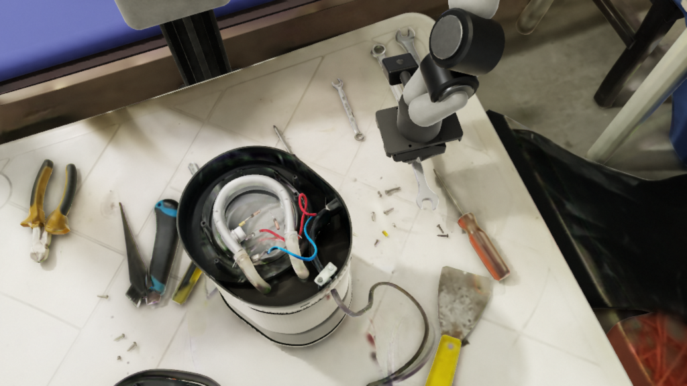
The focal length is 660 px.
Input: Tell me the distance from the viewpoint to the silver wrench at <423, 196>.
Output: 0.922 m
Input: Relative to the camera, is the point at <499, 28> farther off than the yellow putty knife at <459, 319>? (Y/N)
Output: N
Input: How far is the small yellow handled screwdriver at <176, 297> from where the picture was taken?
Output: 0.913 m
